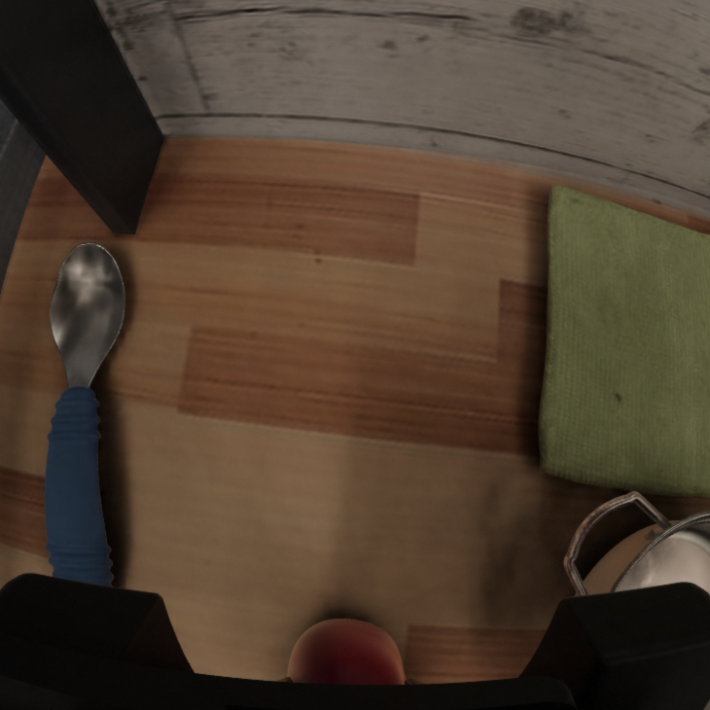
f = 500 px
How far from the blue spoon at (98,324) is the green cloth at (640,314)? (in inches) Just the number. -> 7.7
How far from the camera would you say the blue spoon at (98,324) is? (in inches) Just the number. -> 6.5
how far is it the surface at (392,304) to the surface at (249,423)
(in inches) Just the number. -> 2.4
